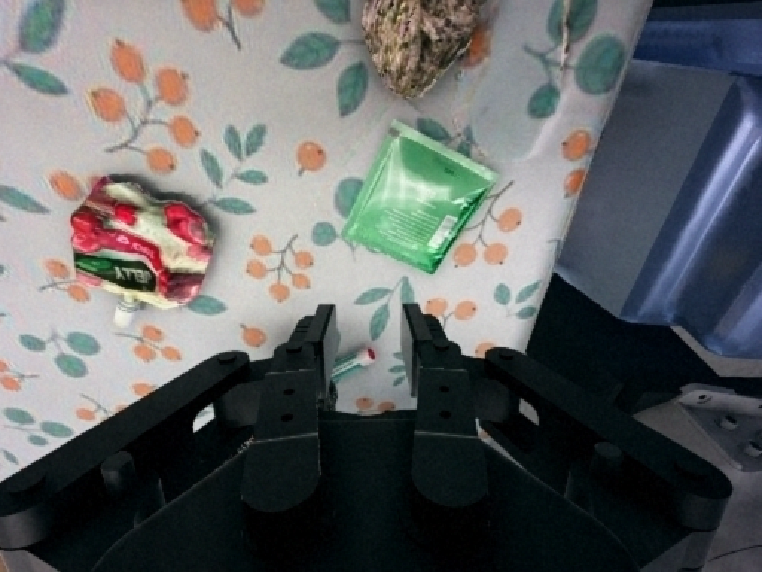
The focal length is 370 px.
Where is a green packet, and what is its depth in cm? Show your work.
Pixel: (427, 219)
Endpoints: (391, 257), (446, 147)
Size in pixels = sqrt((446 - 391)^2 + (257 - 147)^2) = 123 px
True size ≈ 9.9 cm
Distance from the camera = focal length * true size / size in pixels = 370 * 9.9 / 123 = 29.8 cm
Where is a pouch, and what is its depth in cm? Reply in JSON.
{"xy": [177, 242], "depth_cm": 27.5}
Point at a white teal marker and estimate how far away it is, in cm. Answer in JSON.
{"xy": [340, 370], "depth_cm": 38.4}
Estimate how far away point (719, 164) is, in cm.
33.9
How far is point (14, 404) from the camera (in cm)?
41.9
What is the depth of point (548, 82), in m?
0.252
